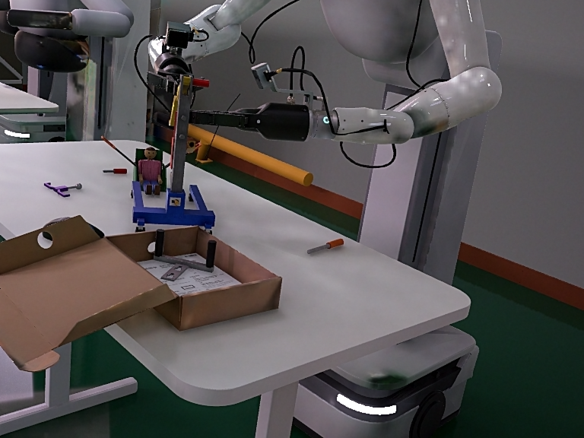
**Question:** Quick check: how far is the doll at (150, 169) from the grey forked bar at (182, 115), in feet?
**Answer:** 1.2

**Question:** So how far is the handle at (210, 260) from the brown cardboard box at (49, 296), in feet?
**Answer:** 0.9

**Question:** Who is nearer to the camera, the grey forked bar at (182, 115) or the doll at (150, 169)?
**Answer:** grey forked bar

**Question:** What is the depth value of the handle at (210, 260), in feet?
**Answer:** 3.6

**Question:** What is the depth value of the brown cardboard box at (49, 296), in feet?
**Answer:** 3.0

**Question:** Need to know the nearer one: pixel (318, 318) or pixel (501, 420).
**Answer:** pixel (318, 318)

